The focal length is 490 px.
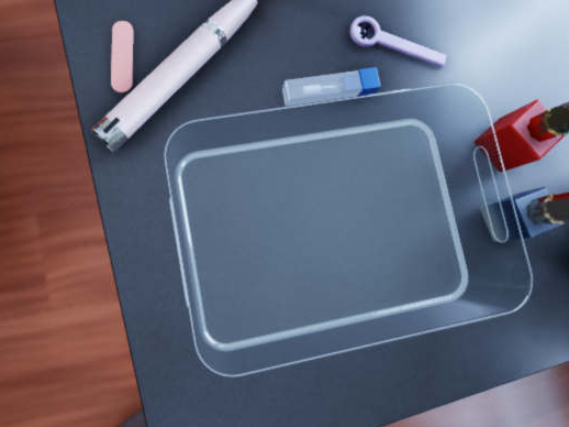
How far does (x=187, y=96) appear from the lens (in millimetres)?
316

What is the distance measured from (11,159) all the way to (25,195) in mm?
82

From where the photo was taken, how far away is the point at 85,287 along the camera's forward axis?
0.987 m

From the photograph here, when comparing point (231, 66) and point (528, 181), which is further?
point (528, 181)

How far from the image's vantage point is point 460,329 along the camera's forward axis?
0.331m

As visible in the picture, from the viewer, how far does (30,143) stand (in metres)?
0.997

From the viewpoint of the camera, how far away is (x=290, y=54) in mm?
332

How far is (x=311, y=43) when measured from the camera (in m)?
0.335

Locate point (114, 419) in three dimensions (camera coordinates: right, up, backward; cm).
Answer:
(-33.4, -40.1, -97.2)

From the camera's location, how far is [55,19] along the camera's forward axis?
1033 millimetres

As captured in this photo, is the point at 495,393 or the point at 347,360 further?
the point at 495,393

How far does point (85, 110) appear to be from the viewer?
11.96 inches

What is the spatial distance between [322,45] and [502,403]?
3.416 feet

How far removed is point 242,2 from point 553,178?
25.1 cm

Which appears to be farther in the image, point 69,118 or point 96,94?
point 69,118

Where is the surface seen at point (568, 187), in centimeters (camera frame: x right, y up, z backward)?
(20.3, 1.9, -35.7)

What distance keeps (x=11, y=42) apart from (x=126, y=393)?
30.45 inches
